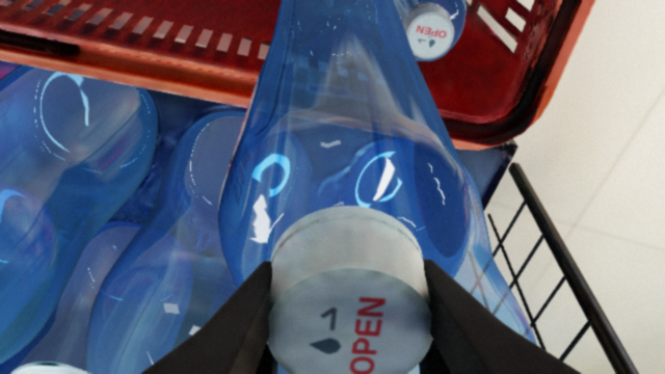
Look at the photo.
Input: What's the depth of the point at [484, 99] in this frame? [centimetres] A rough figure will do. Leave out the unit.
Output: 39
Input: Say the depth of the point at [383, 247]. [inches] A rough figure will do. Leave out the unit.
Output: 4
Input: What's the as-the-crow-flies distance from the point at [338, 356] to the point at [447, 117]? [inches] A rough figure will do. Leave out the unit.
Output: 11
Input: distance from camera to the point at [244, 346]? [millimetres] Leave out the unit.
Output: 79
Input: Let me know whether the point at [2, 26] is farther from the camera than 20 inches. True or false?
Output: false
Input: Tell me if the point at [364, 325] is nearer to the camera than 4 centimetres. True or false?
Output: false
